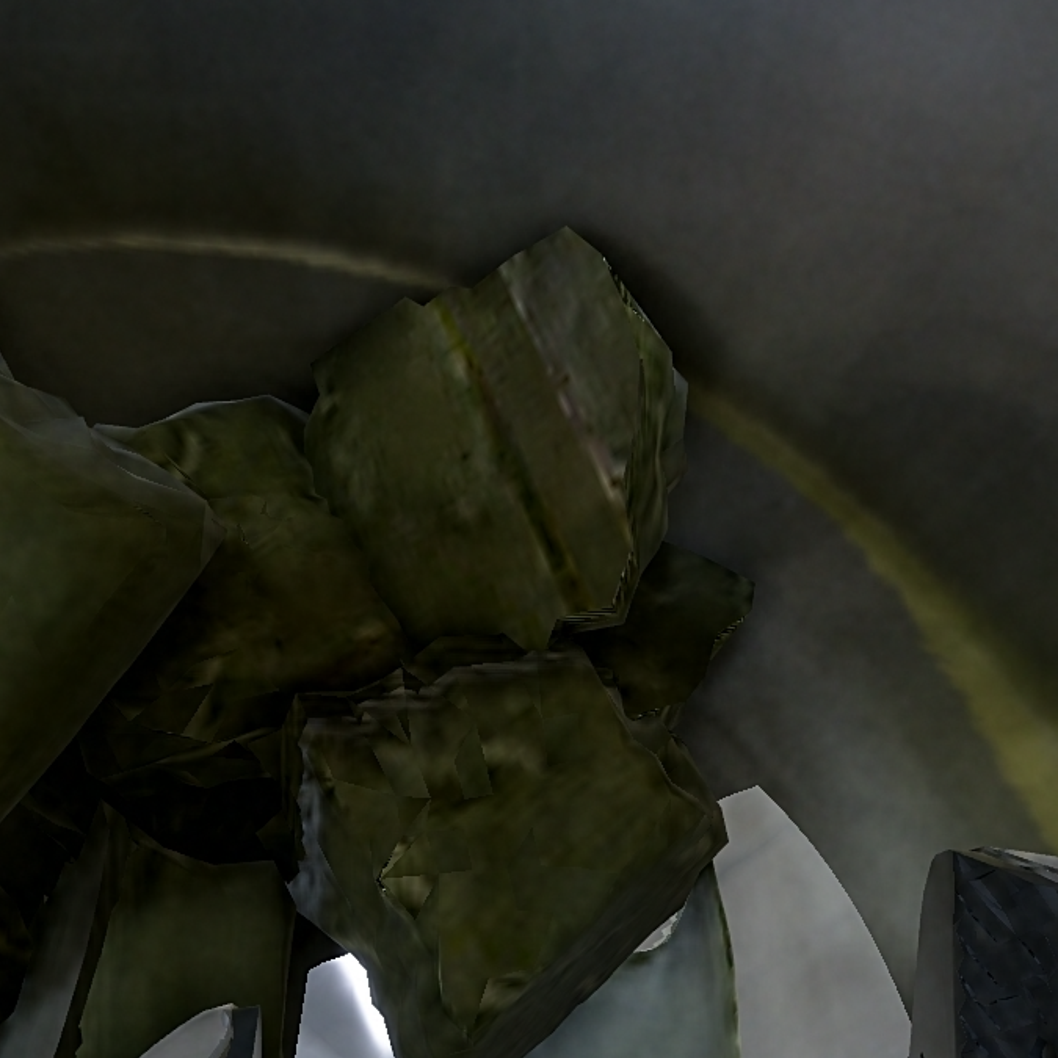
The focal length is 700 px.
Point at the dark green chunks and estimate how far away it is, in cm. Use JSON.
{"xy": [436, 409], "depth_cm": 9.2}
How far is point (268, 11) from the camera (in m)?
0.070
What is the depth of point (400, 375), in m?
0.096
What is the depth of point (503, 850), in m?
0.069
